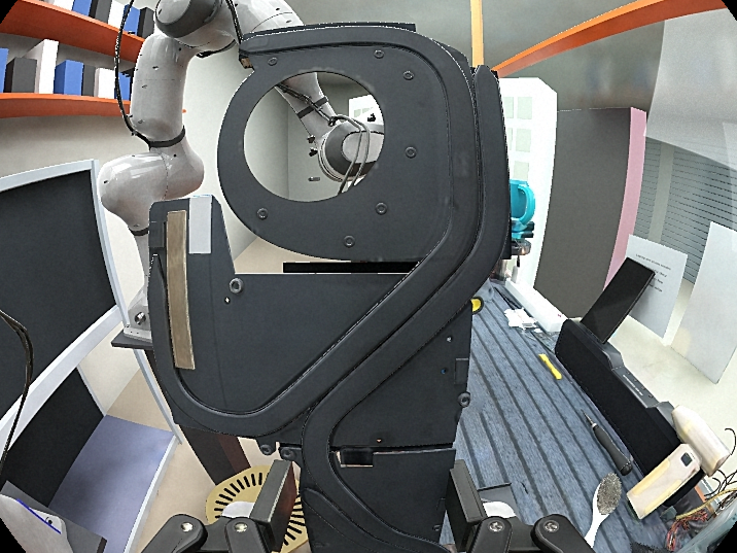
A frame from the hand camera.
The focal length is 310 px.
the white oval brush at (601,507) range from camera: 22.2 cm
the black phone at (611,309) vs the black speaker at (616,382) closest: the black speaker
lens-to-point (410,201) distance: 9.7 cm
